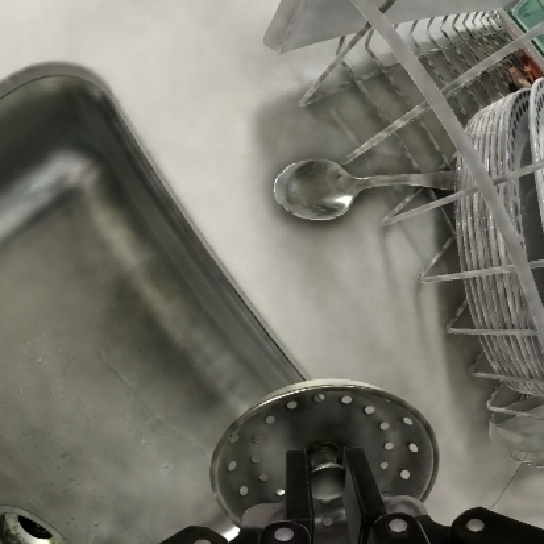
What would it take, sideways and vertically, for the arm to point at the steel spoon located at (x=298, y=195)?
In the plane perpendicular to the gripper's axis, the tool must move to align with the steel spoon located at (x=298, y=195) by 0.9cm left and 10.9cm up.
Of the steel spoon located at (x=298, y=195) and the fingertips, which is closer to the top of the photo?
The steel spoon located at (x=298, y=195) is closer to the top edge than the fingertips.
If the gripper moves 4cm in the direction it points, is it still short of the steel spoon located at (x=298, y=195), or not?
yes
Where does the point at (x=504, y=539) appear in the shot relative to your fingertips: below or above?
In the shot, the point at (x=504, y=539) is below the fingertips.
